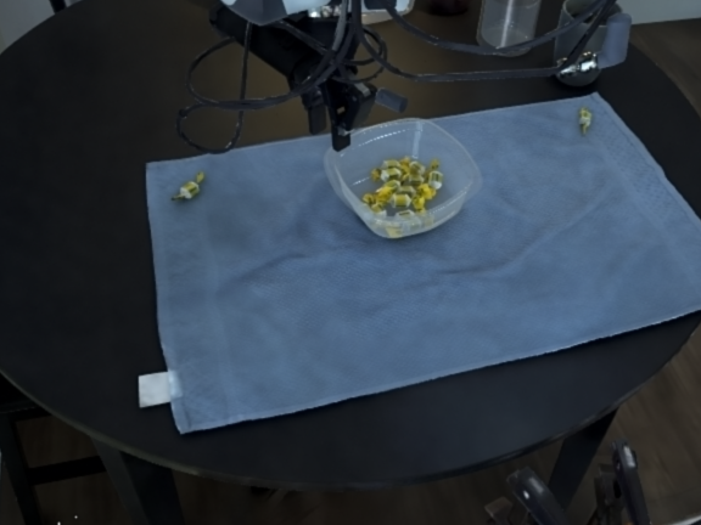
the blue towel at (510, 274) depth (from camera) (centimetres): 88.8
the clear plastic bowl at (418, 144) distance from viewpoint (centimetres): 101.1
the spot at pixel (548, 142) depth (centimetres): 105.8
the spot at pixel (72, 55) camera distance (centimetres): 117.9
